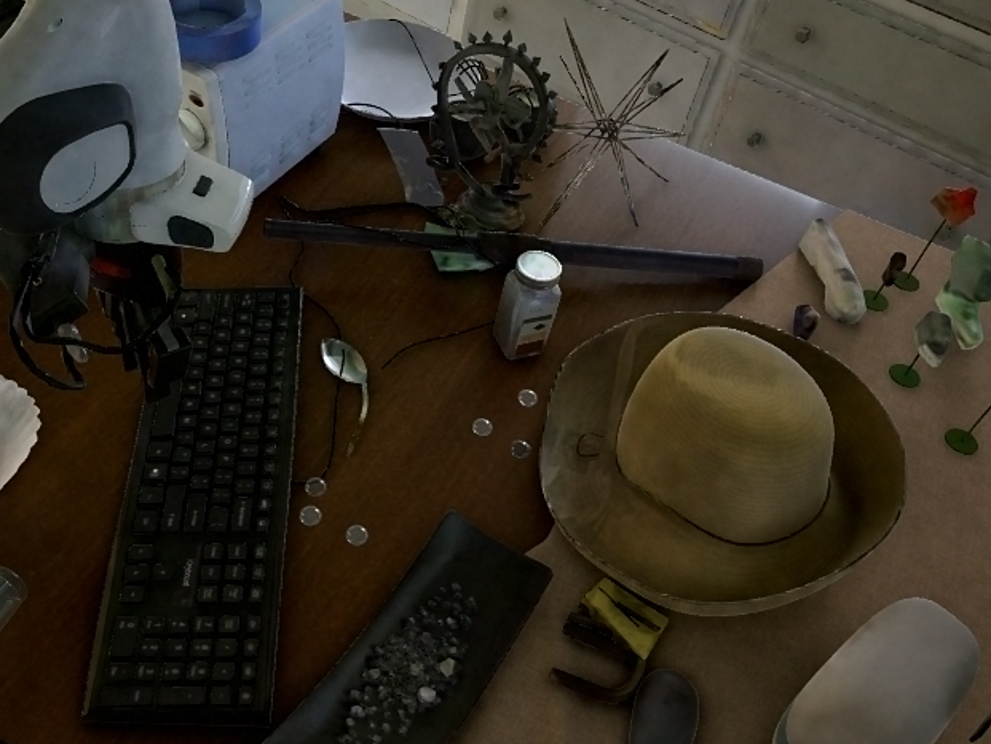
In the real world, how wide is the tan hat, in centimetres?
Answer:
31.0
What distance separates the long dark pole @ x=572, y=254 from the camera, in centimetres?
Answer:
108.7
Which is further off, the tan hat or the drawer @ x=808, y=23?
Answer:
drawer
